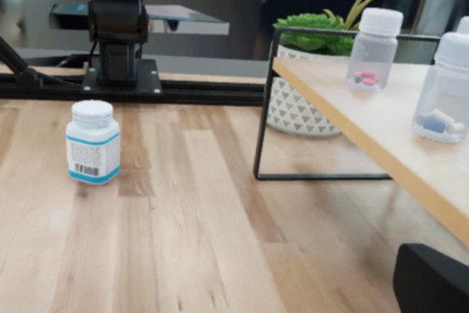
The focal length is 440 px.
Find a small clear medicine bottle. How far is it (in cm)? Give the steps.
Pixel: (454, 103)
Opposite edges: (437, 140), (460, 67)
Size in pixels = √((460 - 437)² + (140 - 67)²) = 77 px
Physical size ≈ 4.6 cm
Distance = focal length × physical size / size in pixels = 440 × 4.6 / 77 = 26.3 cm
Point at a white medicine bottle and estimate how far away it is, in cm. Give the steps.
Pixel: (87, 159)
Opposite edges: (92, 127), (92, 184)
Size in pixels = 184 - 127 = 57 px
Physical size ≈ 6.2 cm
Distance = focal length × physical size / size in pixels = 440 × 6.2 / 57 = 47.9 cm
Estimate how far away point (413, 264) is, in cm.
7.3
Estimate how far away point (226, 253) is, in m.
0.391
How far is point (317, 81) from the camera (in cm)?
37.8
